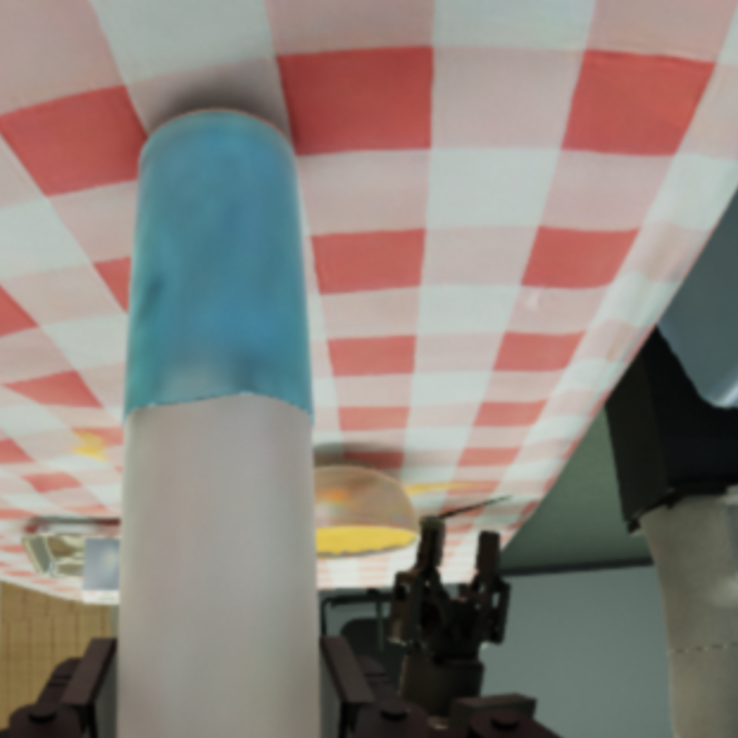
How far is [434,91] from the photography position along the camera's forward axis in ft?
0.609

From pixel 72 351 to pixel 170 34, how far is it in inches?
7.19

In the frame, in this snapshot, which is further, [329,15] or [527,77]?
[527,77]

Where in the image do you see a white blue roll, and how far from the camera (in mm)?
[239, 439], 136 mm

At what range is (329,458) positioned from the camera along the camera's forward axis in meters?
0.470

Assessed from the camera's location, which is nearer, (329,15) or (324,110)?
(329,15)

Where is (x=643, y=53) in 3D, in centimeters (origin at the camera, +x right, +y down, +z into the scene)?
(7.8, -8.9, 17.1)

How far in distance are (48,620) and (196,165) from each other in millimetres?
1384

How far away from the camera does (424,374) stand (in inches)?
13.93

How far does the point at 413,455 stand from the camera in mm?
470

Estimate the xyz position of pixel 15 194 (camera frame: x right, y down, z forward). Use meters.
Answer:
(-0.109, -0.061, 0.199)

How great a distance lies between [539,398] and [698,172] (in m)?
0.190

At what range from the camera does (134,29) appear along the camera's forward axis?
15.4 centimetres

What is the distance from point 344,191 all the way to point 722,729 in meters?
0.588

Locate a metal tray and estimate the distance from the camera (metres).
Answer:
[55, 560], 0.736 metres

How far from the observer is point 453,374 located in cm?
35.5

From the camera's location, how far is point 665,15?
15.9 centimetres

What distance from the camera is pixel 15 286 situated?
0.247 meters

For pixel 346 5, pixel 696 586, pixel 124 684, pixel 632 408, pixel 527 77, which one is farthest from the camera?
pixel 632 408
